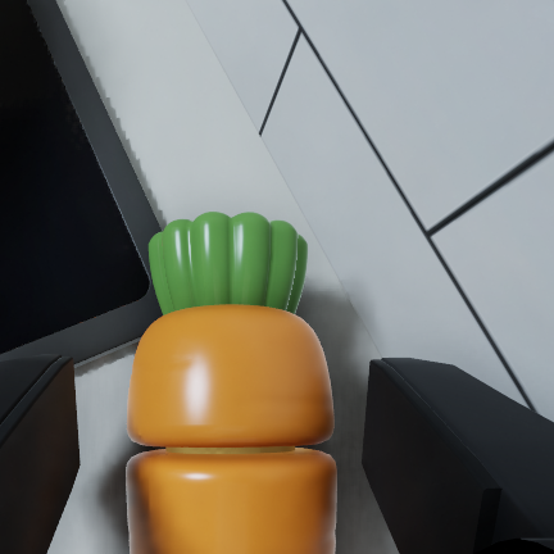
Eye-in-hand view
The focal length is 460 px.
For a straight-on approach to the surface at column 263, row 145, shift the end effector 1.1 centimeters right and 4.7 centimeters up.
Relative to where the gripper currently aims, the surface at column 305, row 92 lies 1.7 centimeters right and 5.8 centimeters up.
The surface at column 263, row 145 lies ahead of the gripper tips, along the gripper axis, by 6.2 centimeters.
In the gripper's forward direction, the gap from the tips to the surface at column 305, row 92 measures 3.8 centimeters.
